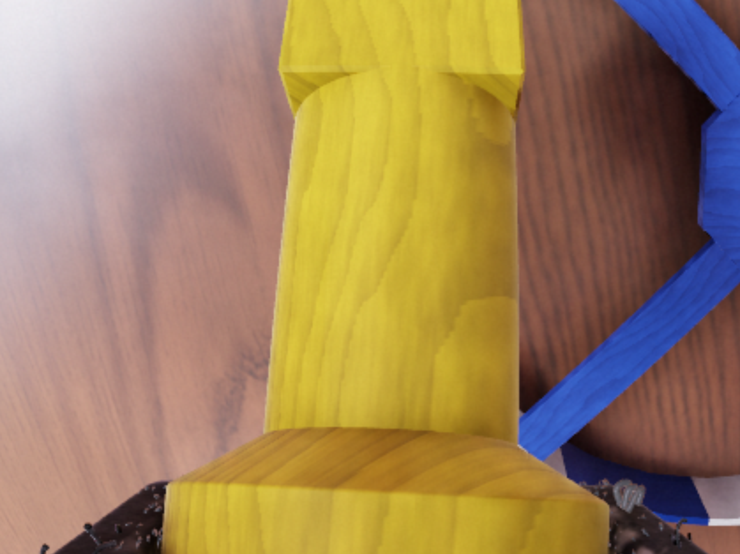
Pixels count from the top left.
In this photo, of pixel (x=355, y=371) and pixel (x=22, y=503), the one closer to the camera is pixel (x=355, y=371).
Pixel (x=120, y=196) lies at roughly 10 inches from the camera.
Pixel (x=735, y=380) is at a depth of 10 inches.
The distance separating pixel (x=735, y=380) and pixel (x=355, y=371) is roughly 9 inches.
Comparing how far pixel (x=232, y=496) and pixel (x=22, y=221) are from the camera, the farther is pixel (x=22, y=221).
